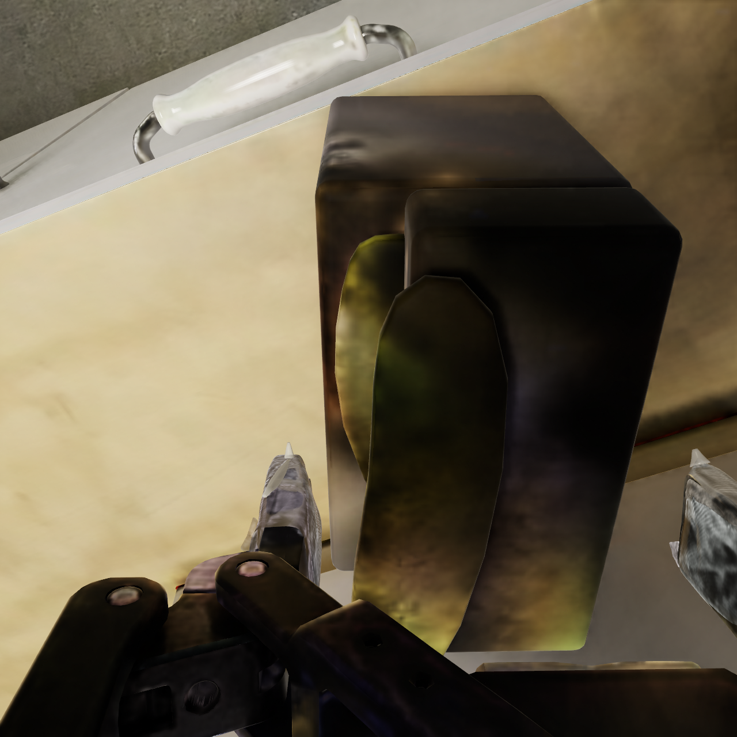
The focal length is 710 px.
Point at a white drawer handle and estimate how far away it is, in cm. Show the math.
Location: (289, 61)
Opposite edges: (134, 134), (400, 27)
Size in pixels = √((400 - 134)² + (134 - 27)²) = 287 px
Actual size ≈ 12.9 cm
Depth = focal length × actual size / size in pixels = 710 × 12.9 / 287 = 31.9 cm
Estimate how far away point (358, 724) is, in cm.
9.4
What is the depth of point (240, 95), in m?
0.313
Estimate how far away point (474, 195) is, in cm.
14.9
